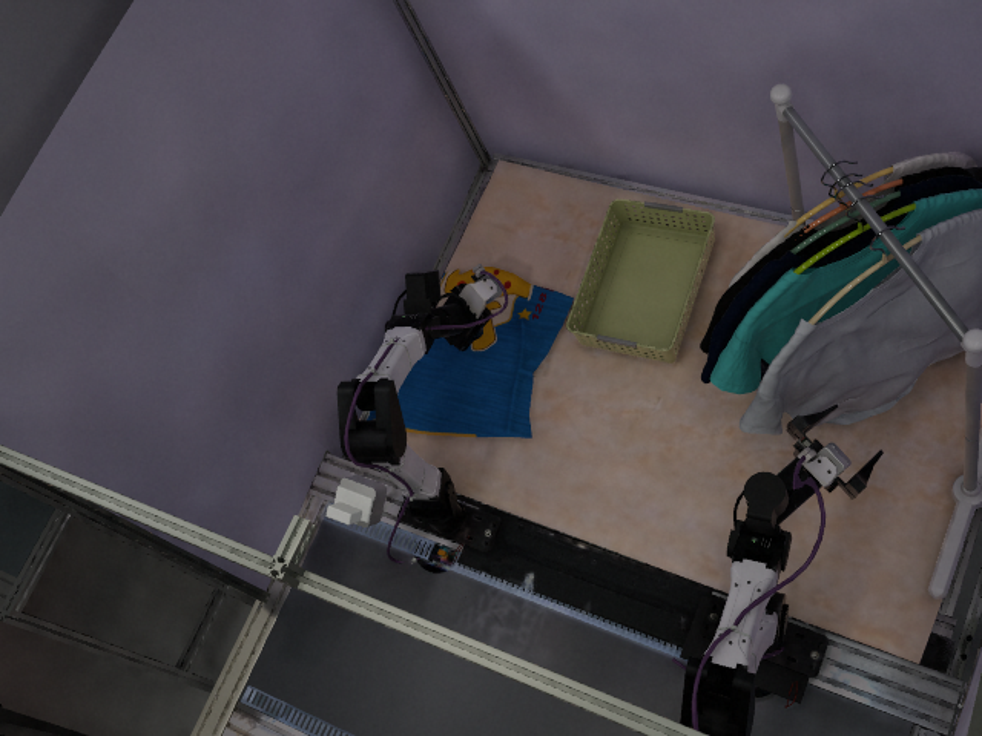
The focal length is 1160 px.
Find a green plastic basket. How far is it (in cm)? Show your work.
Pixel: (651, 307)
Endpoints: (617, 352), (666, 204)
Span in pixels = √((666 − 617)² + (352 − 204)²) = 156 px
Real span ≈ 30.7 cm
Depth = focal length × real span / span in pixels = 1160 × 30.7 / 156 = 228.3 cm
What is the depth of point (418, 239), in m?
2.436
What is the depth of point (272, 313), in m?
2.061
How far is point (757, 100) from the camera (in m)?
1.986
